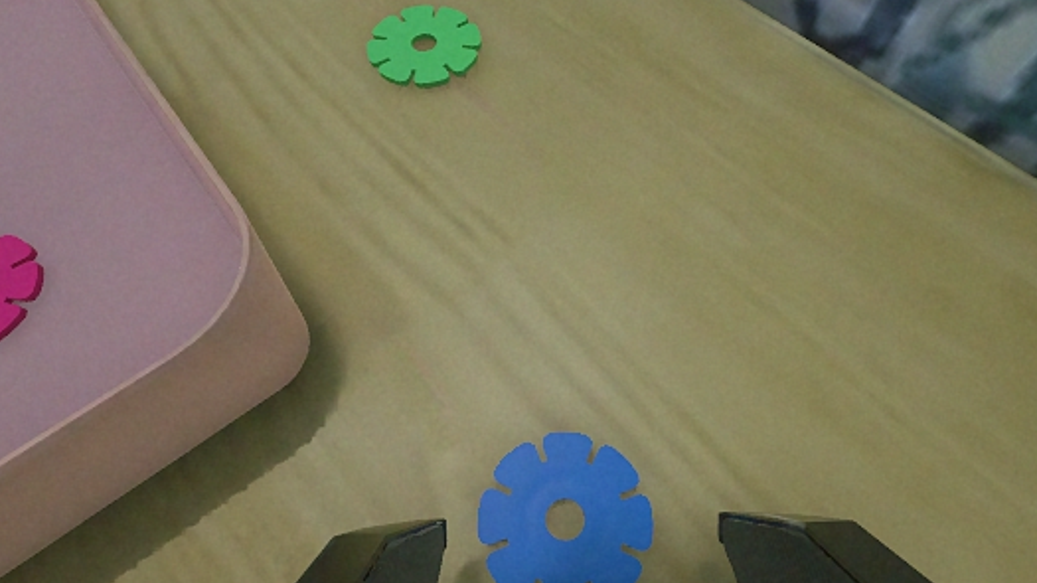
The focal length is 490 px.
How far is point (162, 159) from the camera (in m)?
0.161
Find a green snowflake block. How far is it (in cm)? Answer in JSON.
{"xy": [449, 30], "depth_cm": 18.5}
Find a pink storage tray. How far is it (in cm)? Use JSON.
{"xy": [139, 196], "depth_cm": 15.5}
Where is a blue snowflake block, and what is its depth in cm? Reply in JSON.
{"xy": [554, 481], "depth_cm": 12.2}
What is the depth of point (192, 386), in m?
0.102
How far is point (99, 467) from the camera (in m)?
0.104
